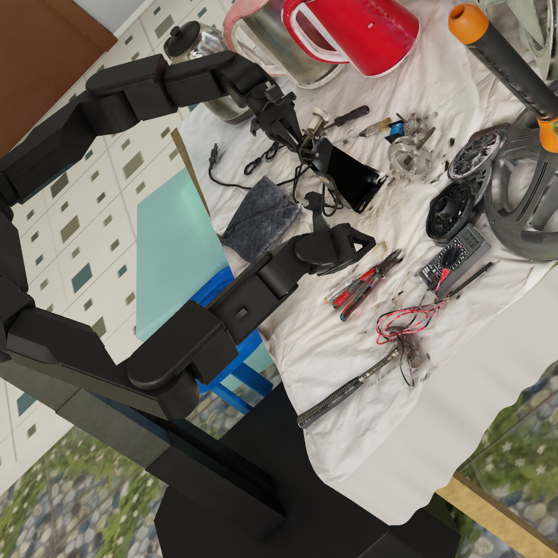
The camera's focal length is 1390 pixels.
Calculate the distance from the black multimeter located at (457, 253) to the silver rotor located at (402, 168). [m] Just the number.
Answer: 0.26
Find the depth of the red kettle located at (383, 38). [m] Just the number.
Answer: 2.85
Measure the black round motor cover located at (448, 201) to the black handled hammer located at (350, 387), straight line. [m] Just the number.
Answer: 0.37
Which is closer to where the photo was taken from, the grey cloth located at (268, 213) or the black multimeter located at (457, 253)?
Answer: black multimeter
